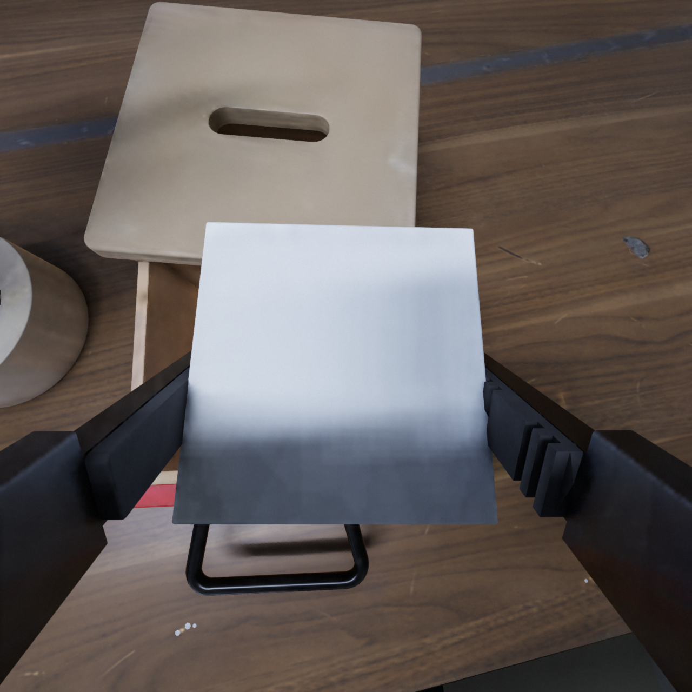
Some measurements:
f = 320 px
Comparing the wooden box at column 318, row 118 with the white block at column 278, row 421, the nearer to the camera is the white block.
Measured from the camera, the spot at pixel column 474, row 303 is 7 centimetres away.
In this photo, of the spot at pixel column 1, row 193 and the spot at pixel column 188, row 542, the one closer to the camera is the spot at pixel column 188, row 542.
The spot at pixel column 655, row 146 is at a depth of 30 centimetres.
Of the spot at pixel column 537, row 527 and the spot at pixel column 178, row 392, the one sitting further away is the spot at pixel column 537, row 527.
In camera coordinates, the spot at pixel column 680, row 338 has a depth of 26 centimetres.
